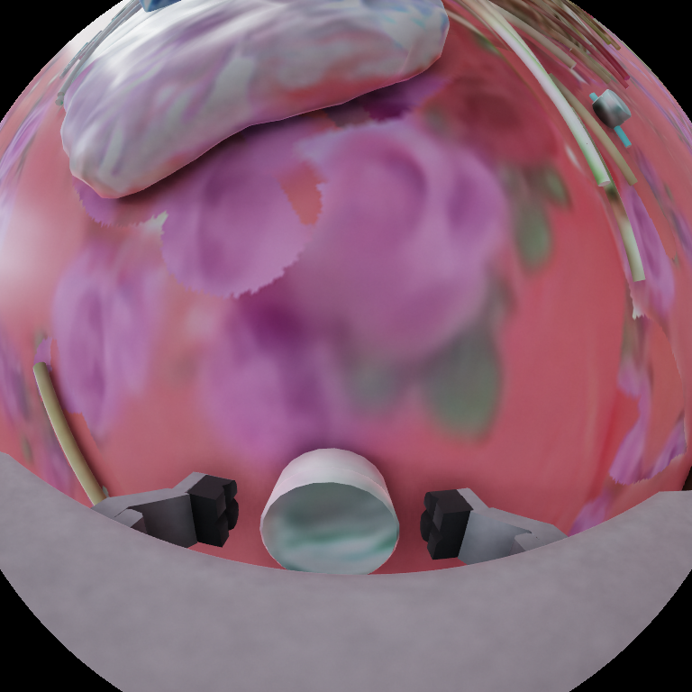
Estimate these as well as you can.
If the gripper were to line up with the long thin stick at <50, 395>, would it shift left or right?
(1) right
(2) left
2
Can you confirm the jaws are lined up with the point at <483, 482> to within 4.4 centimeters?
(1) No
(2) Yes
1
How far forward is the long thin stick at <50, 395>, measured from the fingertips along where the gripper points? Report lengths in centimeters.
0.5 centimeters
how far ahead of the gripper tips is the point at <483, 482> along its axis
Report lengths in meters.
0.011 meters
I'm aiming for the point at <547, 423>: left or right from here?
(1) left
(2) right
2
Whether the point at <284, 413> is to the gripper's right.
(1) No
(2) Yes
1
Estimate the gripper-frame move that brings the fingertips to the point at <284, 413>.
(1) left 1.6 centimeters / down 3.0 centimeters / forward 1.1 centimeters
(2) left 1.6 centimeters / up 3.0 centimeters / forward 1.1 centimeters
2
